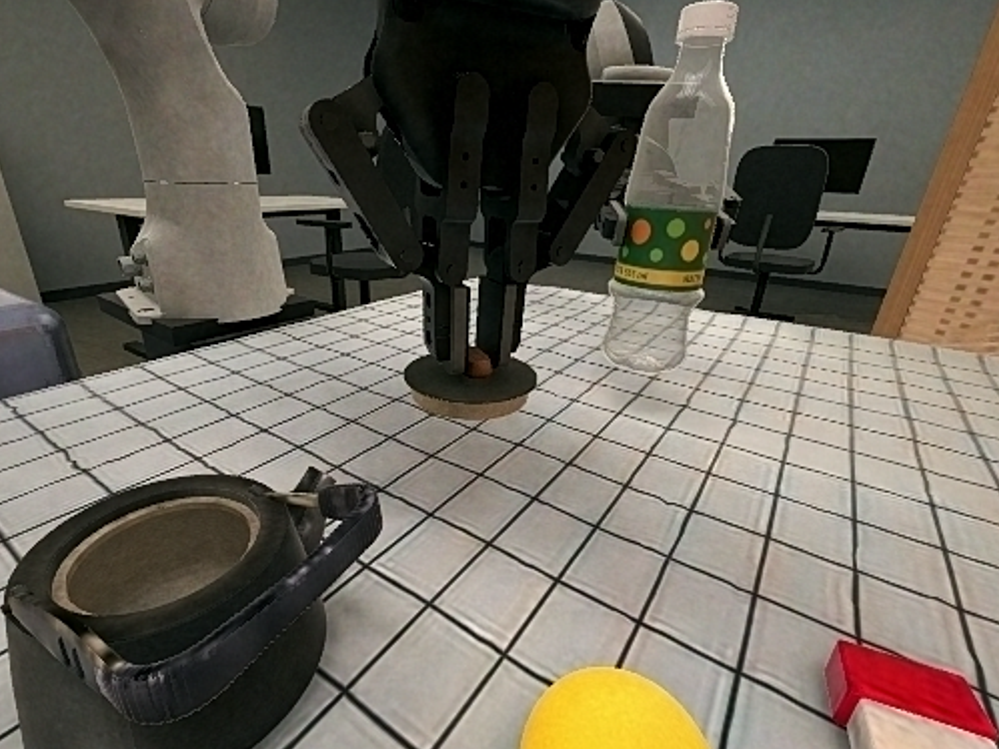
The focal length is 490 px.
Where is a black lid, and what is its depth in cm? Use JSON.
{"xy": [431, 387], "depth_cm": 20.2}
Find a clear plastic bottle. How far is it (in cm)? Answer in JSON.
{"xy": [677, 163], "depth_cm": 30.9}
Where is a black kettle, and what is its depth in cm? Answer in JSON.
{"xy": [177, 591], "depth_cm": 20.8}
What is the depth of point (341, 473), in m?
0.301
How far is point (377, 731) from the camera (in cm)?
16.2
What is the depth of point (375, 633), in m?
0.197
